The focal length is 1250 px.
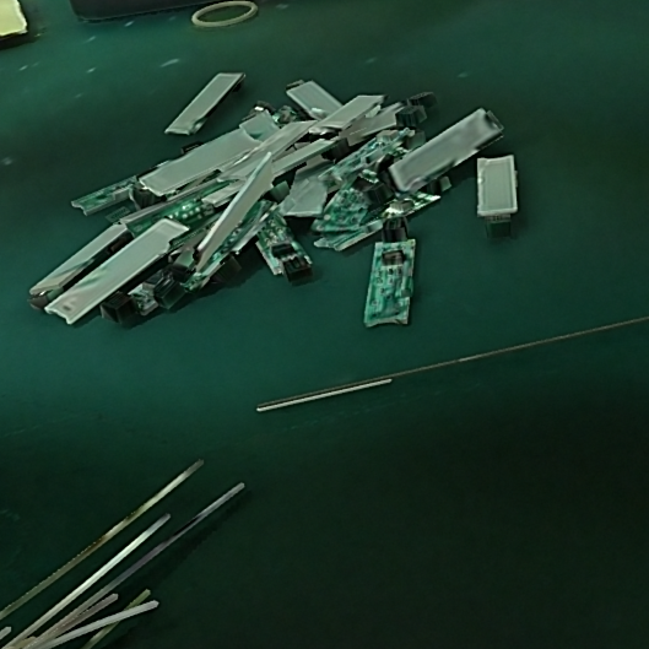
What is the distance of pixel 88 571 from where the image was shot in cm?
19.8

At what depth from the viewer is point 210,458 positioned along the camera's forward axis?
8.53 inches

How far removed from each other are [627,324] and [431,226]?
0.202 feet

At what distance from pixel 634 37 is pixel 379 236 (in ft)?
0.402

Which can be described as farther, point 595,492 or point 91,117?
point 91,117

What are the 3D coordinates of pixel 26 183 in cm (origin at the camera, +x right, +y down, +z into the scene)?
(-7.8, -3.7, 33.0)

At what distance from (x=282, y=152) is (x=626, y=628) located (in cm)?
16.7

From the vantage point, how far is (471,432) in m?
0.210

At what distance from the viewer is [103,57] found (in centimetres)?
40.7

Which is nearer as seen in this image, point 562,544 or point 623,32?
point 562,544

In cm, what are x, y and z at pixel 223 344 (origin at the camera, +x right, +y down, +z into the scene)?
(-2.0, 0.4, 24.7)

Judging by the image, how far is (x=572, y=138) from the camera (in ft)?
0.981

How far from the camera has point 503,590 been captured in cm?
17.8

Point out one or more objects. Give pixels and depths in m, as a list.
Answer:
- grey rectangular slab (439, 147): 0.288 m
- loose circuit board (216, 96): 0.350 m

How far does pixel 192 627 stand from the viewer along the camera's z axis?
184mm

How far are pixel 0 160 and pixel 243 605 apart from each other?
199 millimetres

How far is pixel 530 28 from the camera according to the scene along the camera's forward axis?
36.6cm
